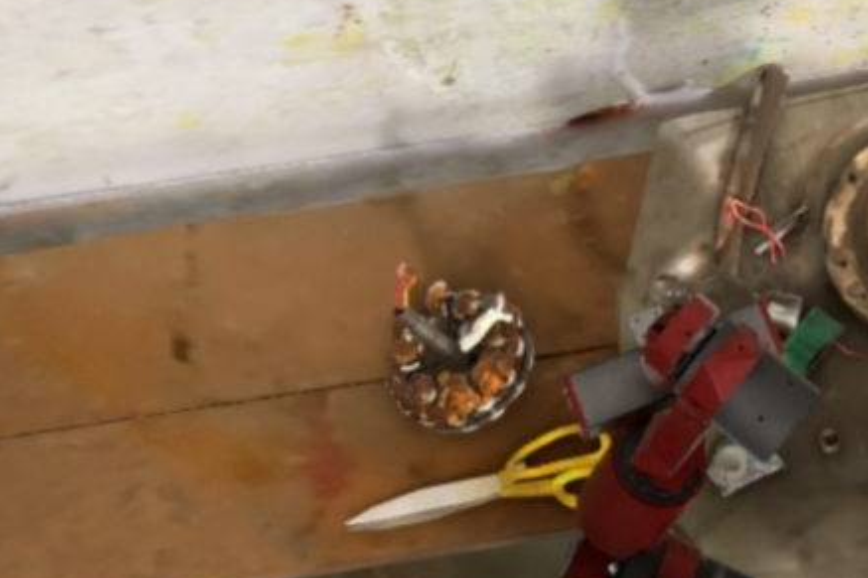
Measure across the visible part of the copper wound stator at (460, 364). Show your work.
Actual size: about 13.1 cm
Endpoints: (454, 432), (467, 290)
Apparent size = sqrt((467 - 454)^2 + (432 - 290)^2) = 143 px
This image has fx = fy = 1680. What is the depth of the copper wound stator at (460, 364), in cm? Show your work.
Depth = focal length * actual size / apparent size = 1680 * 13.1 / 143 = 153.9 cm
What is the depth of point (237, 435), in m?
1.556
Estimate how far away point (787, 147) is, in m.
1.642
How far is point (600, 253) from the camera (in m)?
1.609
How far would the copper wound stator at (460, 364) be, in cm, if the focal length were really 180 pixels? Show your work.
Depth = focal length * actual size / apparent size = 180 * 13.1 / 143 = 16.5 cm
